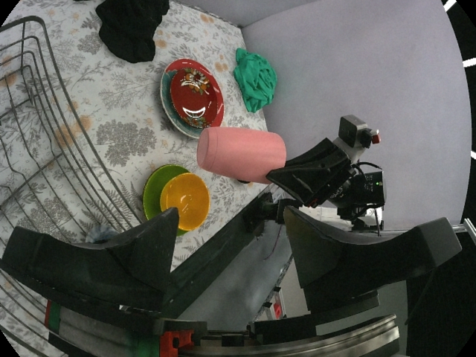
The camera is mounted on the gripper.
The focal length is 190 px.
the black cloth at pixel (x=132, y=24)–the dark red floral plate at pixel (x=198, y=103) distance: 0.258 m
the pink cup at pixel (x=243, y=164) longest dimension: 0.120 m
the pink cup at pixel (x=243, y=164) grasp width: 0.068 m
